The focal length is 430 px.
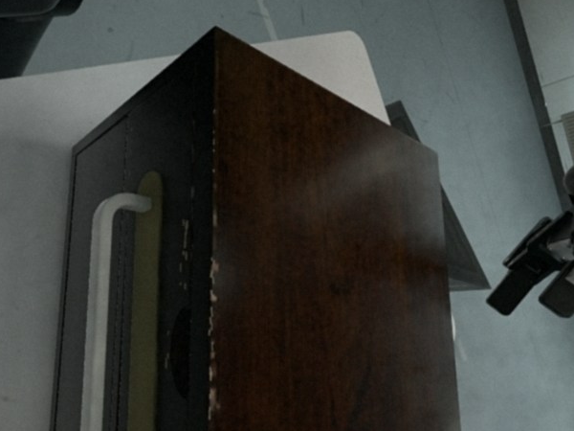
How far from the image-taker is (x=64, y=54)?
115.6cm

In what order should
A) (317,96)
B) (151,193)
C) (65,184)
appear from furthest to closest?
1. (65,184)
2. (317,96)
3. (151,193)

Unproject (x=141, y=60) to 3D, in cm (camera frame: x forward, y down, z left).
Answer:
(44.4, -15.9, 15.5)

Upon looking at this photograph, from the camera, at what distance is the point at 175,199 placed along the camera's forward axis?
0.23 m

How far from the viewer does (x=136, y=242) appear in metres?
0.25

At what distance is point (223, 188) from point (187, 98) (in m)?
0.06

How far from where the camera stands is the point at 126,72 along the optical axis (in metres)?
0.43

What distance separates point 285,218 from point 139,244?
89 millimetres

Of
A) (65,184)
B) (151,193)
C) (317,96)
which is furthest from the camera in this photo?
(65,184)

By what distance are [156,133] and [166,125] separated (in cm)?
1.2

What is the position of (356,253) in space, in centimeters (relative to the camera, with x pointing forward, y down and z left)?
(29.5, 2.6, -4.2)

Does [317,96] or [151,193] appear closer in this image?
[151,193]

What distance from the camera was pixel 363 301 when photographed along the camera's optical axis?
29.0cm

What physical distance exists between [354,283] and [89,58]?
3.991ft

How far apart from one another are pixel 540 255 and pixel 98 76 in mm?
433

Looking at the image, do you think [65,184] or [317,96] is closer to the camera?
[317,96]

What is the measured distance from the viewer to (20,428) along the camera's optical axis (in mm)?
291

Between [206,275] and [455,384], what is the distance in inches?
10.31

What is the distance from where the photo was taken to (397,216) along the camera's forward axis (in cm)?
34.5

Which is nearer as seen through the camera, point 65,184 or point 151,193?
point 151,193

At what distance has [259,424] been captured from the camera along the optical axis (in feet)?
0.67

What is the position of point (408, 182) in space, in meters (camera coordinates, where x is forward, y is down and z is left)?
(0.368, -0.025, -0.091)

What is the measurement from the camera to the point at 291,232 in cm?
25.0
